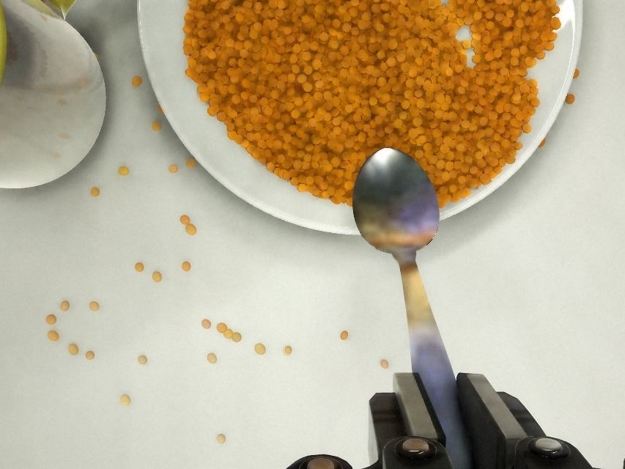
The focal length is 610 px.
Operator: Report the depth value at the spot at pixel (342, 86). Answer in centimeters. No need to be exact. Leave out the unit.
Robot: 27
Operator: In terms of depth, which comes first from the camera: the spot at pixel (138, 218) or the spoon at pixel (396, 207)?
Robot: spoon at pixel (396, 207)
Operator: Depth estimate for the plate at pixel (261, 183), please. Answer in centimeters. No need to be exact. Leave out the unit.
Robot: 27
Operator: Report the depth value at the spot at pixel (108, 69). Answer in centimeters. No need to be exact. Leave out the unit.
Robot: 28
